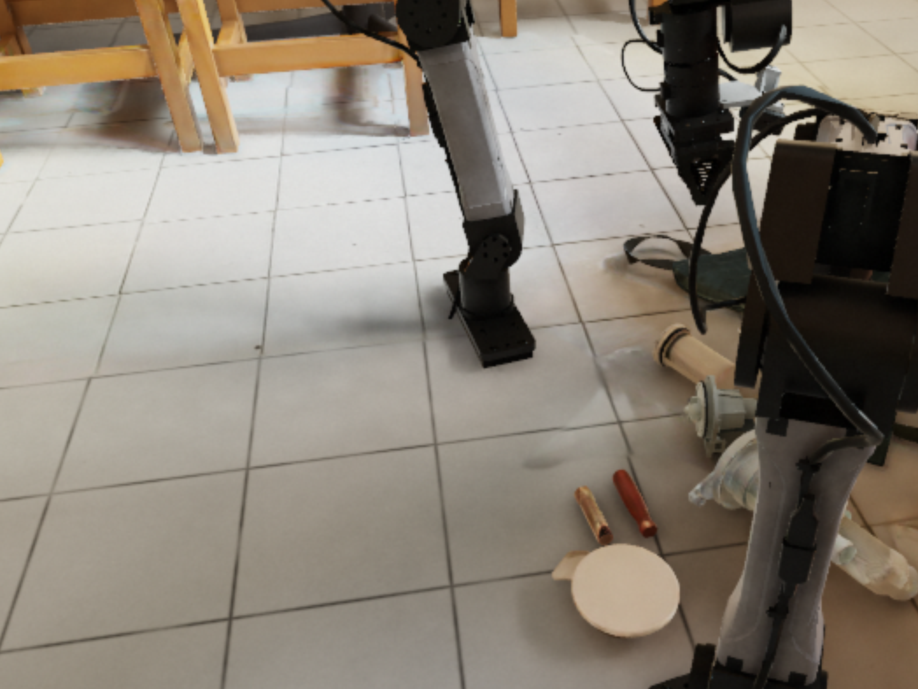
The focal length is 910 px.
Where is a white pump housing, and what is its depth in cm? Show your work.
Position in the image: (880, 579)
Opposite edges: (853, 577), (884, 545)
Size in pixels = sqrt((884 - 853)**2 + (577 - 545)**2) = 45 px
Physical size ~ 3.8 cm
Distance = focal length * physical size / size in pixels = 910 * 3.8 / 45 = 76.8 cm
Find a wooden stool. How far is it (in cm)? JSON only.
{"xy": [295, 58], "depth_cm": 150.2}
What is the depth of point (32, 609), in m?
0.85
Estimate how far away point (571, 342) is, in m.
1.14
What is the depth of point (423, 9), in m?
0.88
